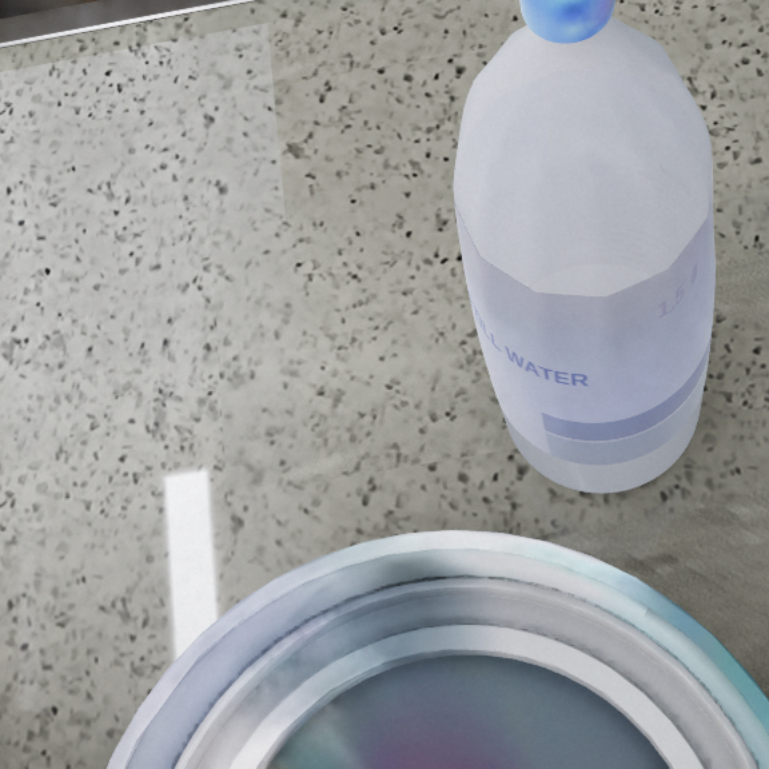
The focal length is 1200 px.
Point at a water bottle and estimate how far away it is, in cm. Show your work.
Position in the image: (613, 393)
Opposite edges: (462, 259), (715, 251)
Span in pixels = √((715 − 462)² + (259 − 251)²) = 253 px
Physical span ≈ 6.2 cm
Depth = focal length × physical span ÷ span in pixels = 1200 × 6.2 ÷ 253 = 29.4 cm
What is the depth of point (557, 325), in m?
0.288
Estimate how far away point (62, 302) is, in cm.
47.5
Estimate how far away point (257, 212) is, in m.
0.480
